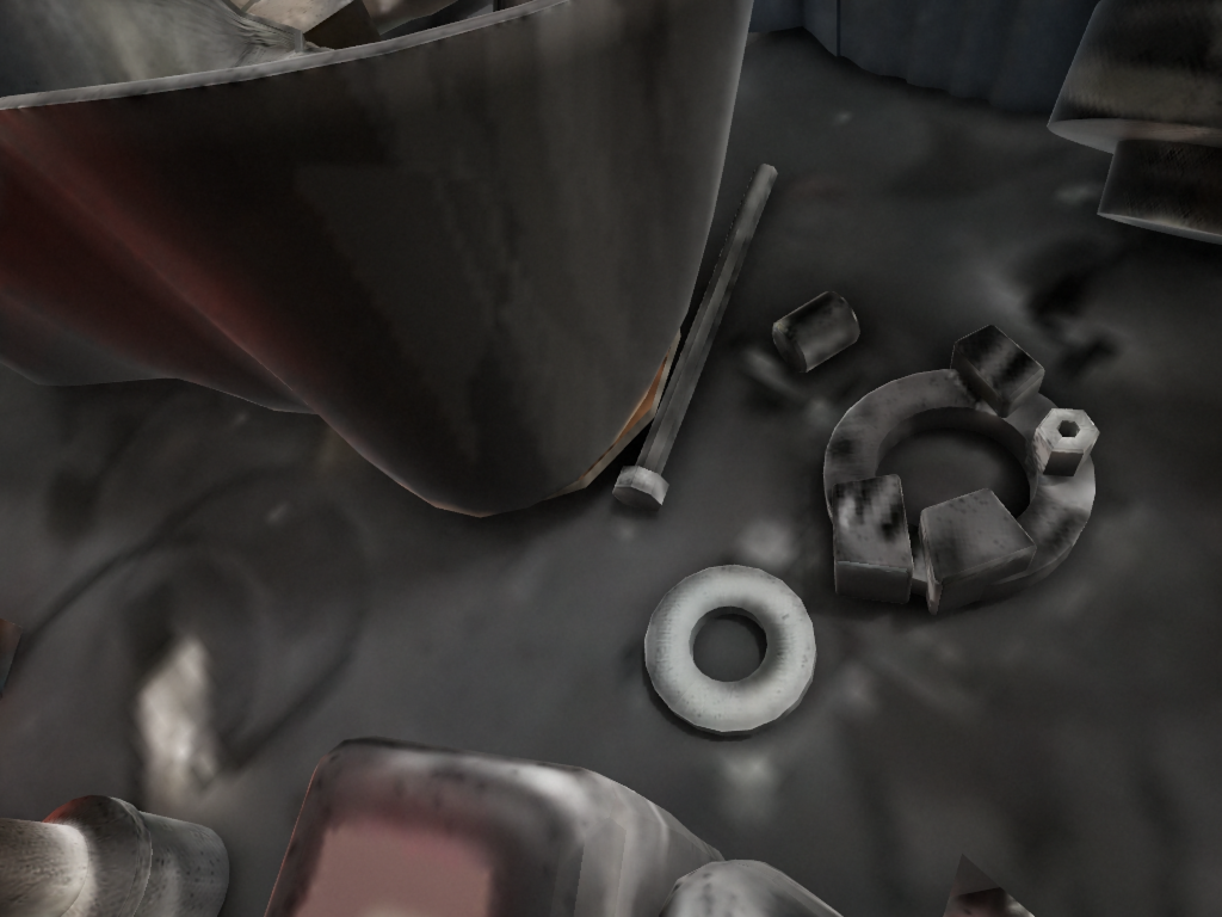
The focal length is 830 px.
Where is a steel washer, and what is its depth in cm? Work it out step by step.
Position in the image: (705, 708)
Opposite edges: (645, 661), (815, 640)
Size in the image = √((815 − 645)² + (661 − 640)²) = 171 px
True size ≈ 2.7 cm
Depth = focal length × true size ÷ size in the image = 830 × 2.7 ÷ 171 = 13.1 cm
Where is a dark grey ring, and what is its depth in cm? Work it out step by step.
Position in the image: (958, 545)
Opposite edges: (834, 557), (1083, 410)
Size in the image = √((1083 − 834)² + (557 − 410)²) = 289 px
True size ≈ 4.4 cm
Depth = focal length × true size ÷ size in the image = 830 × 4.4 ÷ 289 = 12.6 cm
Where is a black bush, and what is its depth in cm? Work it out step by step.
Position in the image: (804, 349)
Opposite edges: (780, 353), (852, 309)
Size in the image = √((852 − 780)² + (353 − 309)²) = 84 px
True size ≈ 1.6 cm
Depth = focal length × true size ÷ size in the image = 830 × 1.6 ÷ 84 = 15.8 cm
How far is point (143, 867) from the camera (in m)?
0.12
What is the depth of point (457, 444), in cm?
12.7
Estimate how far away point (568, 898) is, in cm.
5.3
